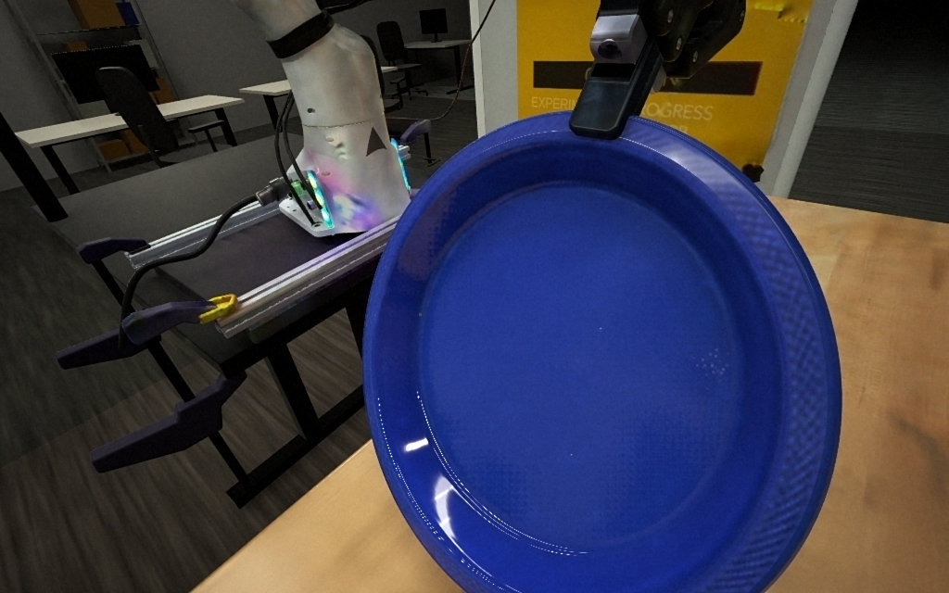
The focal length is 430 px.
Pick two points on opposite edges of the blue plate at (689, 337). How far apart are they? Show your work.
Physical span ≈ 21.4 cm
Opposite edges: (362, 351), (838, 351)
Span in pixels = 838 - 362 = 476 px
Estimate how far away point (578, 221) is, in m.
0.200
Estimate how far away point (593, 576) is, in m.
0.173
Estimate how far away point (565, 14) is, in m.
1.507
